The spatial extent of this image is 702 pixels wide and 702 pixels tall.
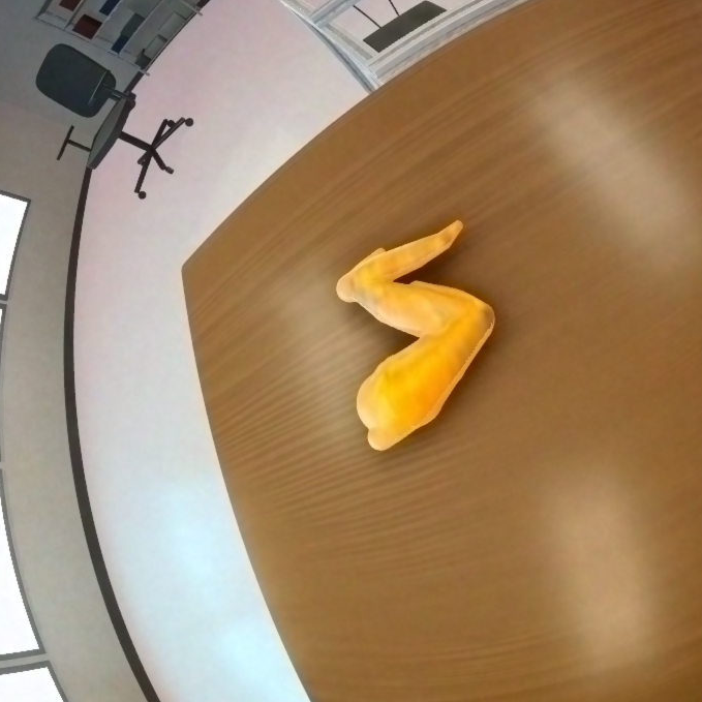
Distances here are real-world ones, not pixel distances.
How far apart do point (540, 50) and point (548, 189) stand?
0.081 metres

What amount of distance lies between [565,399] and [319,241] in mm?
119

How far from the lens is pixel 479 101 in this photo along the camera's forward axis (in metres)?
0.121

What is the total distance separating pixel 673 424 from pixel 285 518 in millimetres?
156

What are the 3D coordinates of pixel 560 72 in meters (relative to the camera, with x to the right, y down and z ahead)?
(0.091, -0.117, 0.101)

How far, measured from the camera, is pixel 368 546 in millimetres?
126

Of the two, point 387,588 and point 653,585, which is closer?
point 653,585

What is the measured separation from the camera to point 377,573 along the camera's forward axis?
122mm

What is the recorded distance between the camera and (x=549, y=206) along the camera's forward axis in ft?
0.345

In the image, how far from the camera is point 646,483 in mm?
79

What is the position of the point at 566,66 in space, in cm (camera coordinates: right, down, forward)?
(9.4, -12.1, 10.0)

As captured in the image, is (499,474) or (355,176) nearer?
(499,474)

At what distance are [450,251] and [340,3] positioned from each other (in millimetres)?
393

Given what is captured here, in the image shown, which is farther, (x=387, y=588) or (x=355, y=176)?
(x=355, y=176)

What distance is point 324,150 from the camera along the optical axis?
16.3 centimetres

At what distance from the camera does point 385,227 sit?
0.139 metres

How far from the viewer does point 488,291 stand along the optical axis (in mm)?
115

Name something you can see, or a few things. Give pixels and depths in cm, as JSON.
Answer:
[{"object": "chicken wing", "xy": [396, 390], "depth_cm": 10.5}]
